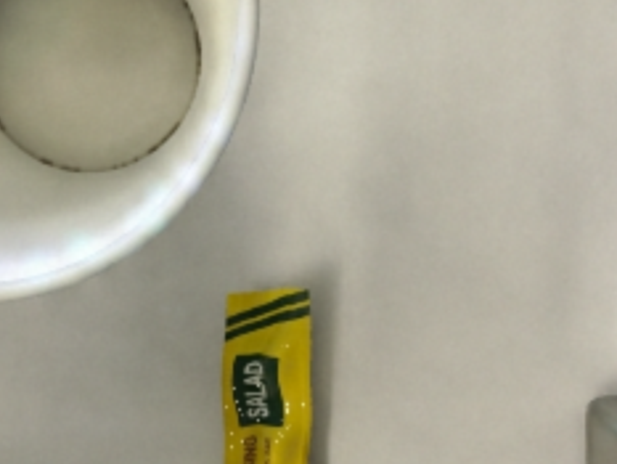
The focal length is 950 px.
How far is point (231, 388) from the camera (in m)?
0.266
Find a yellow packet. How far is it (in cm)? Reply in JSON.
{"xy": [258, 364], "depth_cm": 26.3}
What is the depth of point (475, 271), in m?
0.263
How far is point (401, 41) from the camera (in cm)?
25.4
